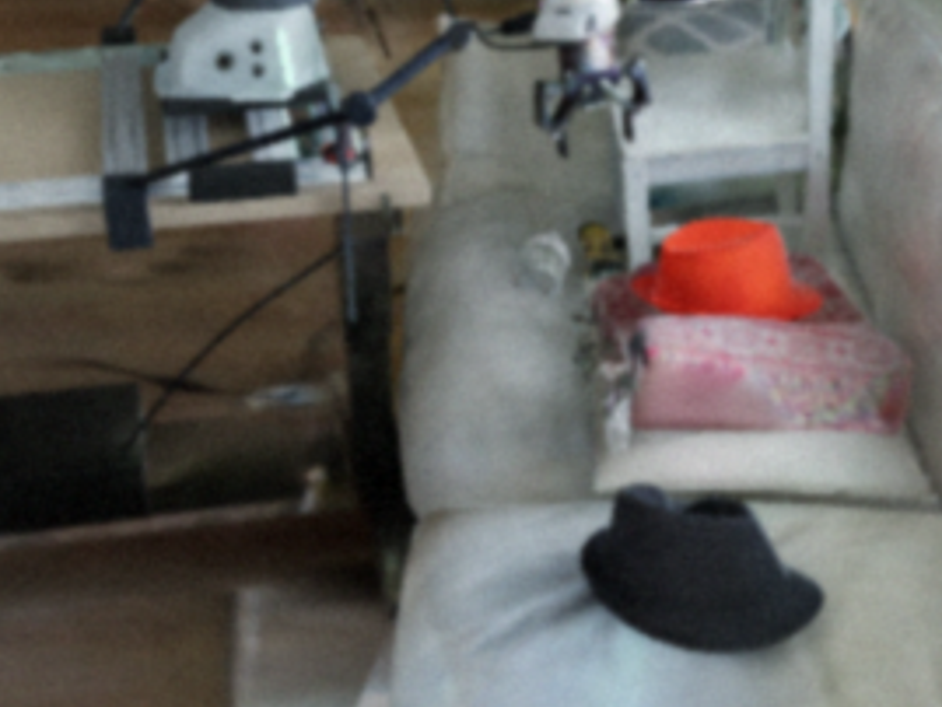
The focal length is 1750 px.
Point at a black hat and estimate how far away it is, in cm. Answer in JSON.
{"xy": [677, 572], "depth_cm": 183.8}
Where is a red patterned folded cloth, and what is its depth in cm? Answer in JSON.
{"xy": [849, 390], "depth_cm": 211.7}
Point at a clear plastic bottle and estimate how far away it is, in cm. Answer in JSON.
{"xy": [548, 264], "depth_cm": 249.2}
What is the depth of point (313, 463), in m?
2.599
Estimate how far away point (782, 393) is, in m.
2.099
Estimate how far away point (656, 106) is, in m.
2.531
